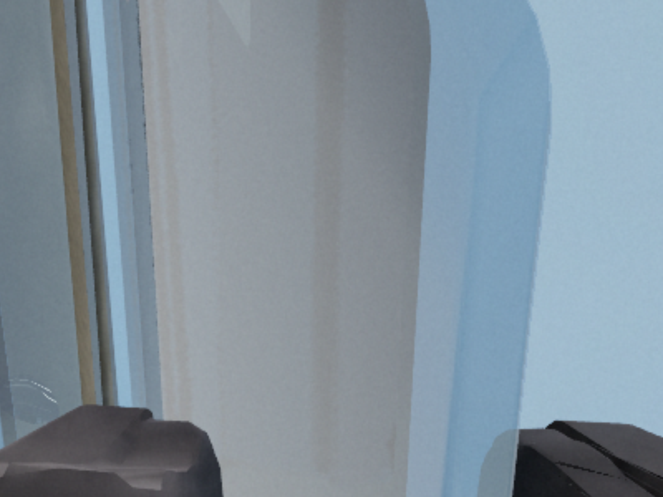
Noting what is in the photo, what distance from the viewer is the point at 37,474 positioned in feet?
0.139

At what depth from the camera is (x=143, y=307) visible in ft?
0.513

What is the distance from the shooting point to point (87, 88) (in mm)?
144

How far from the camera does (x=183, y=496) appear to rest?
0.275ft

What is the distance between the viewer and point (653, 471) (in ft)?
0.302
